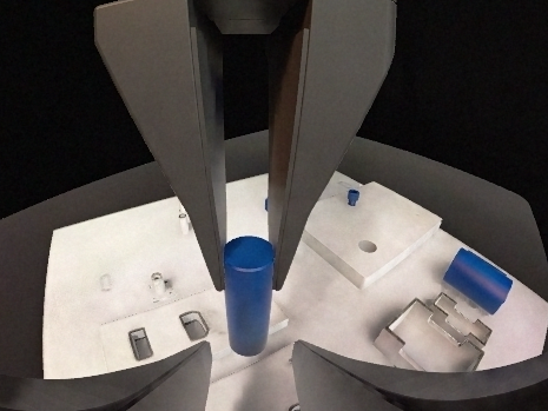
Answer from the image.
[request] What's the distance to the spot at pixel (402, 227) from the camera position?
[reply] About 0.243m
[request] How far does the camera sit from the large blue cylinder @ (477, 280)?
[reply] About 0.162m
[request] Tell me how far it is between the spot at pixel (54, 368) and the large blue cylinder @ (477, 280).
[reply] About 0.308m
[request] I'd like the distance from the camera to the spot at pixel (278, 385).
[reply] About 0.118m
[request] Which is the closer of the two, the spot at pixel (217, 406) or the spot at pixel (339, 311)?
[reply] The spot at pixel (217, 406)
